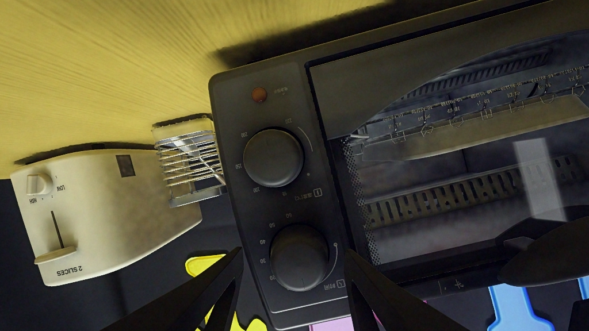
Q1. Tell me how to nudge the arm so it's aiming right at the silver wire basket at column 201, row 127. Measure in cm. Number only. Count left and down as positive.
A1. [11.7, -4.2]

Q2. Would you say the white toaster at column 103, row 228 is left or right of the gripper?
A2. left

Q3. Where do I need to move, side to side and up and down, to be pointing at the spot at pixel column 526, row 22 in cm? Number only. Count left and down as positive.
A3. [-14.0, -12.2]

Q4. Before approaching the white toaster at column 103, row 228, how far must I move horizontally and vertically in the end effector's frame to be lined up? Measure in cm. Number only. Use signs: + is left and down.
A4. [23.7, 7.5]

